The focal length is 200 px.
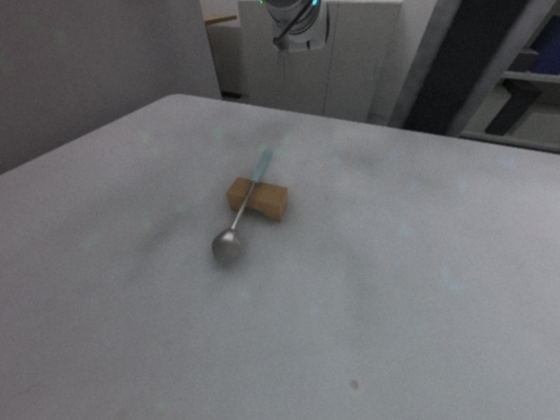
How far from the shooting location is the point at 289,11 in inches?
6.84

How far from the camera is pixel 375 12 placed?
4.149 ft

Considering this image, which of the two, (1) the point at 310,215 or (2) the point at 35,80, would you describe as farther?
(2) the point at 35,80

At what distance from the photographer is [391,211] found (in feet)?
0.716

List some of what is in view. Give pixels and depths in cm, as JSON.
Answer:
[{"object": "spoon", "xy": [226, 245], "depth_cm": 16.7}, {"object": "light brown block", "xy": [277, 205], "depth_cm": 19.2}]

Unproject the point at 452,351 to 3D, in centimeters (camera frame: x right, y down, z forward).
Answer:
(12.1, 9.9, 13.5)

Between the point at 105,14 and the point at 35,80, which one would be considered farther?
the point at 105,14

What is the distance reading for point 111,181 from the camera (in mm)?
263

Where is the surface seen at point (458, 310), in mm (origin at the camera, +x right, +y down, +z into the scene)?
(141, 79, 151)

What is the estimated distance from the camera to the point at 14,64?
0.864 ft

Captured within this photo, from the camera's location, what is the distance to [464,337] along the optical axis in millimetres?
140

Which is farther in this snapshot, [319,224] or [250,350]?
[319,224]

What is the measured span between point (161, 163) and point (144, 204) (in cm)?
8.2

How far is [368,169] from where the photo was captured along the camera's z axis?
27.0 cm

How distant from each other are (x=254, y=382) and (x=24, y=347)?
0.168 m

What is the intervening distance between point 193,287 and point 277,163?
0.619 feet

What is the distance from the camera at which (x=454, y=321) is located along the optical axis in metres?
0.147

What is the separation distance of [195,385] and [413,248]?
0.209m
